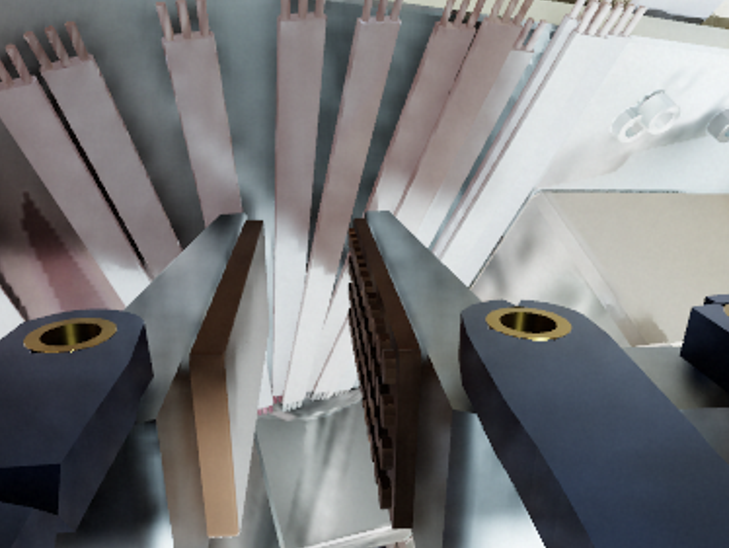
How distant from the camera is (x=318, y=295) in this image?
124 mm

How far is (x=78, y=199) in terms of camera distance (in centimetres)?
8.8

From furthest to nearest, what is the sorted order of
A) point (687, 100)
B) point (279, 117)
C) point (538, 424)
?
point (687, 100) > point (279, 117) > point (538, 424)

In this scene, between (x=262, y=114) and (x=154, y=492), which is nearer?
(x=154, y=492)

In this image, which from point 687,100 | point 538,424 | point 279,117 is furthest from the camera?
point 687,100

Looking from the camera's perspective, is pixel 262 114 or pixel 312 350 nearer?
pixel 262 114

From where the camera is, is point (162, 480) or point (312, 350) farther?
point (312, 350)

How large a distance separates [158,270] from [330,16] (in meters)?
0.05

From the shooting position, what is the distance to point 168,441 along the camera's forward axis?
4.2 centimetres

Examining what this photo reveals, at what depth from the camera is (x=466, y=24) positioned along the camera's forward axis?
0.291 ft

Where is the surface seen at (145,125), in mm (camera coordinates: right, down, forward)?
(-32, -21, 86)

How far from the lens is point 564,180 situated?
0.13 m

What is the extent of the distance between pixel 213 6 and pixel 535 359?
6.3 centimetres

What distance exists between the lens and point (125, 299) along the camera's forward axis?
10.8cm

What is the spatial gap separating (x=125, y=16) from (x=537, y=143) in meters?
0.07

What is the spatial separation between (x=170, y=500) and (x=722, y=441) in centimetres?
4.0

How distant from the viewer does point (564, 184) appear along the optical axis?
0.13 meters

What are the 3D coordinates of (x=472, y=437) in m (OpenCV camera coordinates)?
(0.007, 0.011, 0.041)

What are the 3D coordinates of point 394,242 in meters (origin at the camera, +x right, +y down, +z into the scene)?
(0.004, -0.004, 0.082)

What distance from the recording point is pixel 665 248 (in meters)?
0.12

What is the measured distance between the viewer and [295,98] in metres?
0.09

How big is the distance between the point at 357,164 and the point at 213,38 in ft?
0.10
